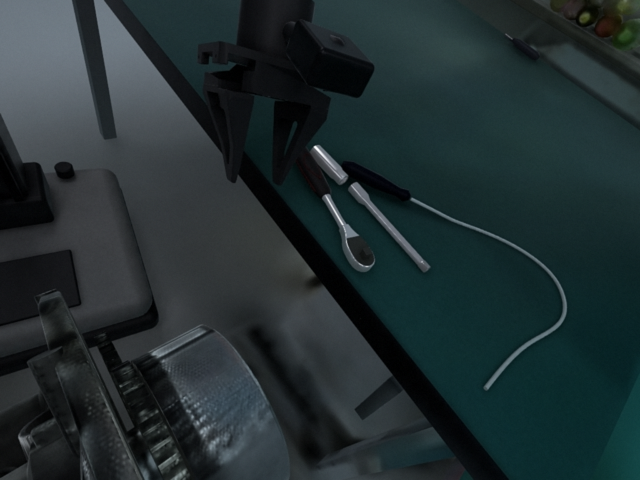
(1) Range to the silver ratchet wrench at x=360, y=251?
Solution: 40.1 cm
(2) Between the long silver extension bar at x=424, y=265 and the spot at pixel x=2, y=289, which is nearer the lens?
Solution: The long silver extension bar at x=424, y=265
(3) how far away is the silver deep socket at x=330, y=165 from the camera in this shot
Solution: 47.5 cm
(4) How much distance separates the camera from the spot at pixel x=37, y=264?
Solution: 76.6 cm
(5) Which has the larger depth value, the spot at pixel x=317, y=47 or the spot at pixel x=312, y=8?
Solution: The spot at pixel x=312, y=8
